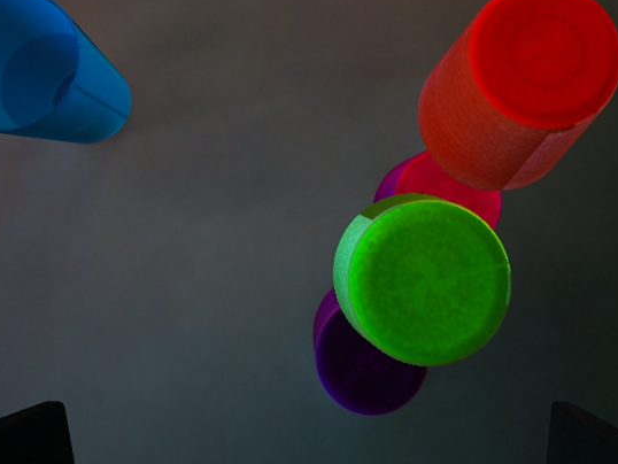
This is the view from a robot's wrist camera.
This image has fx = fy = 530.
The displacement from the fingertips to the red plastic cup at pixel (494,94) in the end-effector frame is 51 millimeters right, 50 millimeters up and 100 millimeters forward.
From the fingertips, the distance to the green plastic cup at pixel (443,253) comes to 87 millimeters.
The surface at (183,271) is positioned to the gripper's left.
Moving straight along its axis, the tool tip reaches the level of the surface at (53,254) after 237 millimeters.
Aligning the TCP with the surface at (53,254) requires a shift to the left.
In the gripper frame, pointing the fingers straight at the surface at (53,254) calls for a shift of 193 millimeters left and 62 millimeters down.
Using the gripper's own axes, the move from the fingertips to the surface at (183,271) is 110 millimeters left, 72 millimeters down and 232 millimeters forward.
